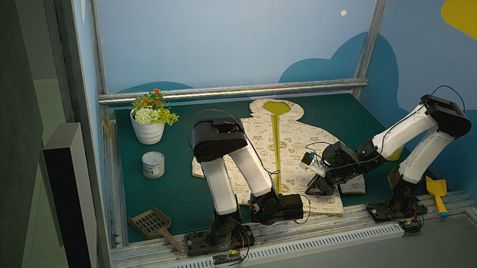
As the crow flies, the round food tin near (154, 161) to the potted plant near (153, 121) is 0.5ft.
Given the brown slotted scoop and the round food tin, the farther one from the lens is the round food tin.
